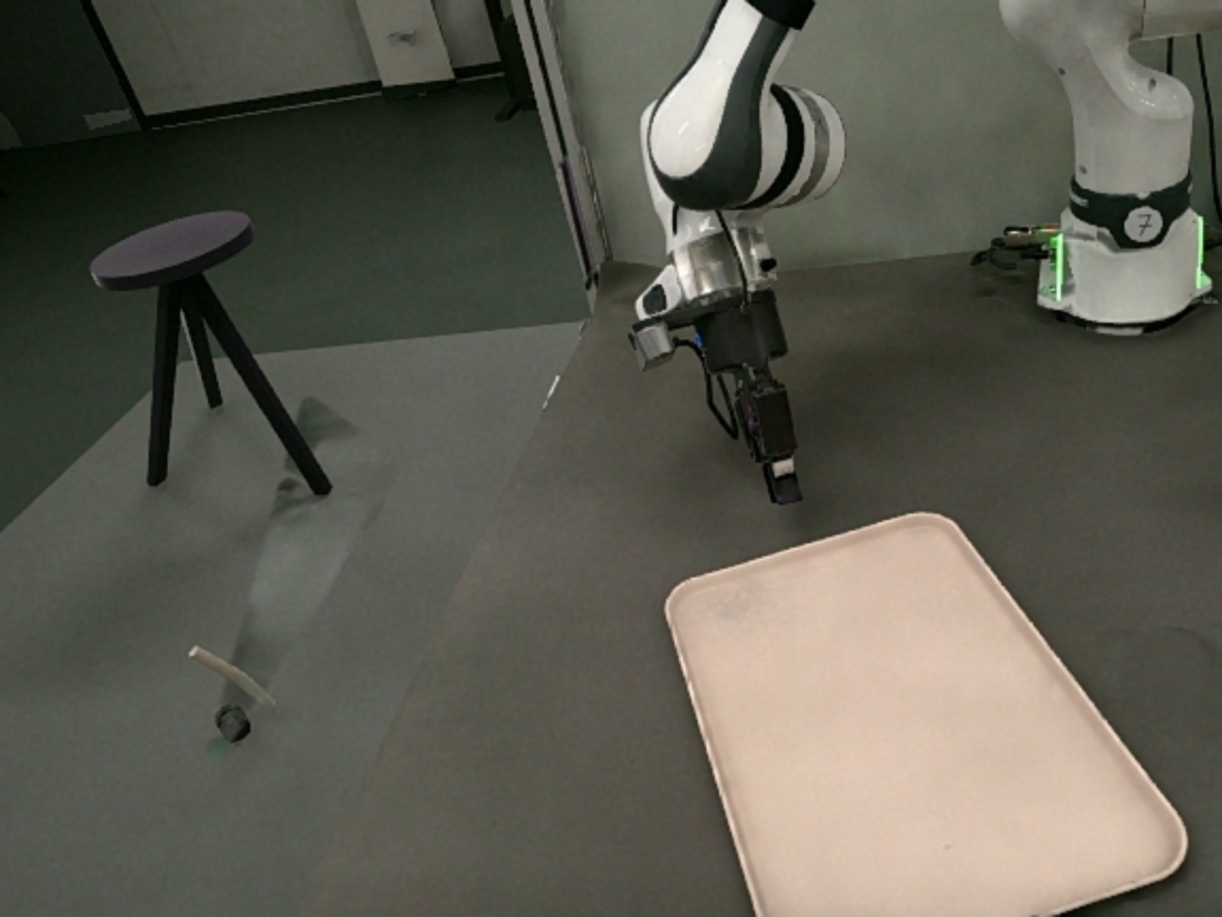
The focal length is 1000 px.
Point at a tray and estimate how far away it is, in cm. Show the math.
Pixel: (902, 644)
Edges: (719, 793), (1077, 685)
Size in pixels = sqrt((1077 - 719)^2 + (793 - 685)^2) = 374 px
Physical size: about 26.7 cm
Distance from the camera = focal length * physical size / size in pixels = 1000 * 26.7 / 374 = 71.4 cm
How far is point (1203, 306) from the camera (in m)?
1.12
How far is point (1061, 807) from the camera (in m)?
0.65
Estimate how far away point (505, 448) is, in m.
2.56
